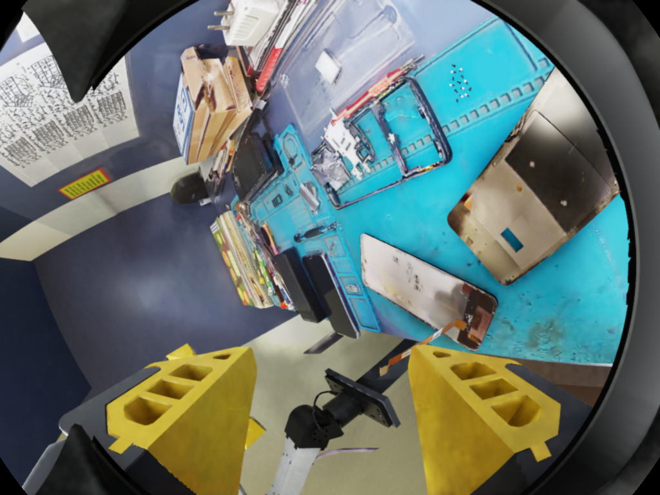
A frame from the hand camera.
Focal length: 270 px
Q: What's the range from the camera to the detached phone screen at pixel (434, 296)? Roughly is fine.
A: Around 23 cm.
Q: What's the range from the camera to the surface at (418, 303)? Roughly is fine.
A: Around 25 cm.
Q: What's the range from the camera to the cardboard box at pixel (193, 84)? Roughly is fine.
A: Around 25 cm.
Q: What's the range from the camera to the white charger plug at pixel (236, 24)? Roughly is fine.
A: Around 19 cm.
